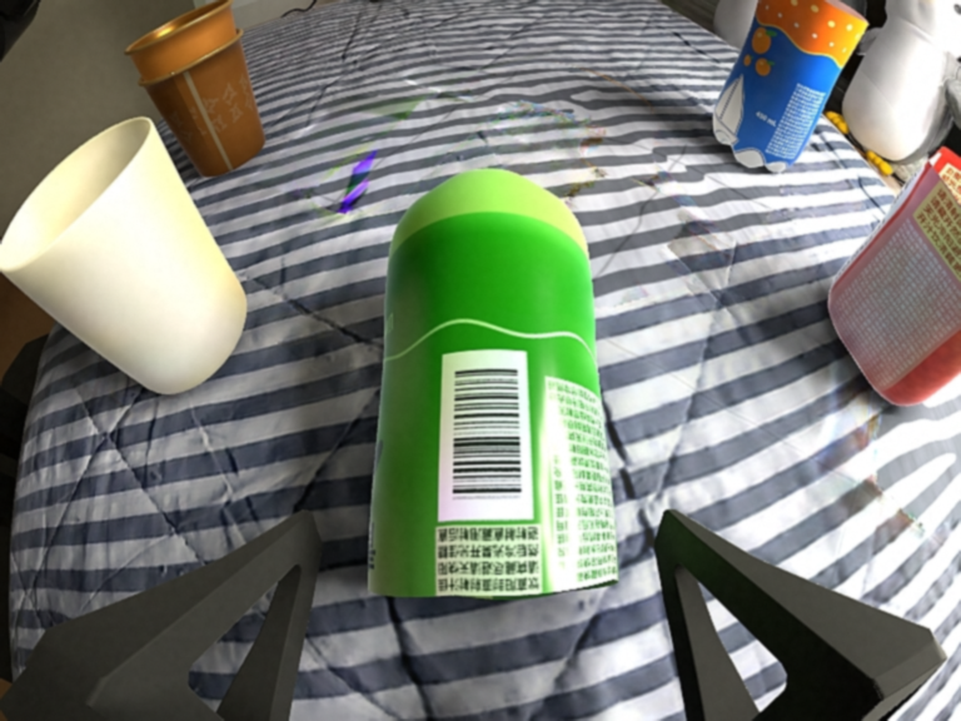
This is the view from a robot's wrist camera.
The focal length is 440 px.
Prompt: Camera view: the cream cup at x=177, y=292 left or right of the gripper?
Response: Looks like left.

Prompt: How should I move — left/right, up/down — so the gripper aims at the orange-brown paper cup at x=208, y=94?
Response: Move 6.2in to the left and 5.9in up.

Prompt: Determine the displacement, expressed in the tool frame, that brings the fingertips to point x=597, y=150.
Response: Go 2.5in to the right, 4.2in up and 7.2in forward.

